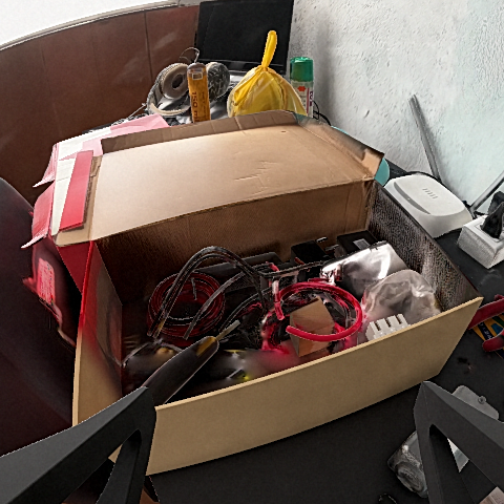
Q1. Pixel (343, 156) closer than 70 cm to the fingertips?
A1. yes

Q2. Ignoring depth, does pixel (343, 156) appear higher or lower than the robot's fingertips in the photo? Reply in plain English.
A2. Pixel (343, 156) is higher in the photo.

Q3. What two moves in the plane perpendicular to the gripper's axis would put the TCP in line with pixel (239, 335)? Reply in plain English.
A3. In the gripper's own frame, pointing the fingers straight at pixel (239, 335) calls for a shift of 4.7 cm to the left and 12.7 cm down.

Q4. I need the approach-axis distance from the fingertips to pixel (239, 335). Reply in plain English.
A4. The approach depth from the fingertips to pixel (239, 335) is about 23.1 cm.

